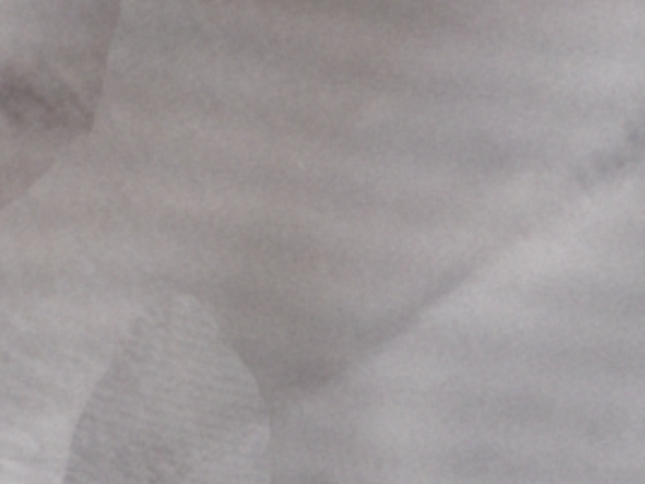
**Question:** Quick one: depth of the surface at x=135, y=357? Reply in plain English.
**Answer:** It's roughly 15 cm from the lens.

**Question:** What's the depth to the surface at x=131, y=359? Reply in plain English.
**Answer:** It's 15 cm away.

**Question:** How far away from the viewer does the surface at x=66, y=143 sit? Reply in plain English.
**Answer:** 14 cm from the camera.

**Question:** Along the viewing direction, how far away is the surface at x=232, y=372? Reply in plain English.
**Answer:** Around 15 cm.

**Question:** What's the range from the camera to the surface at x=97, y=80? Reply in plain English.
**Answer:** About 13 cm.

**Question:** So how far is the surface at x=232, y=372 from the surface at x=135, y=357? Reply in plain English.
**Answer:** Approximately 1 cm.

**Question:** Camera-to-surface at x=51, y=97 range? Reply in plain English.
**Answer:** Somewhere near 14 cm.

